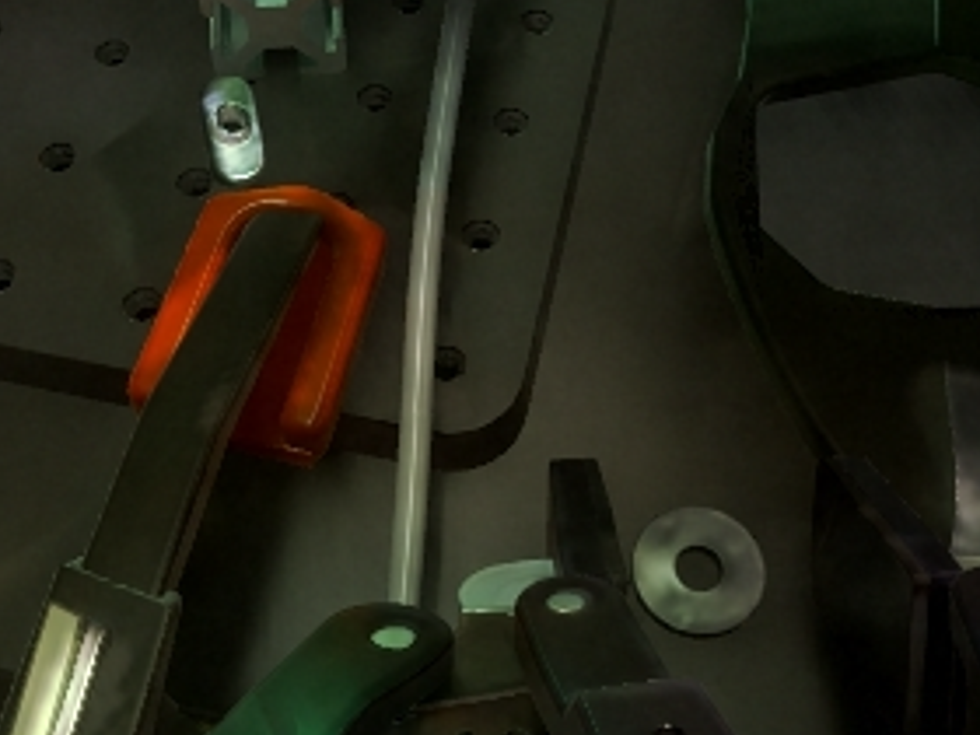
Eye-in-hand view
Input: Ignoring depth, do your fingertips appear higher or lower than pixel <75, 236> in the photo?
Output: In the photo, the fingertips appear lower than pixel <75, 236>.
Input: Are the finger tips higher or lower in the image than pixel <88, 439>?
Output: In the image, the finger tips appear lower than pixel <88, 439>.
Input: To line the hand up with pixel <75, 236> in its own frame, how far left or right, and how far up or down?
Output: The gripper should go 10.0cm to the left and 3.5cm up.
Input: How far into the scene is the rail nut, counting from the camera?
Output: I'd say 20.2cm.
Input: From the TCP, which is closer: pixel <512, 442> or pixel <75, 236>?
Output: pixel <512, 442>
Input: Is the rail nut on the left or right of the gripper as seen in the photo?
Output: For the rail nut, it's left.
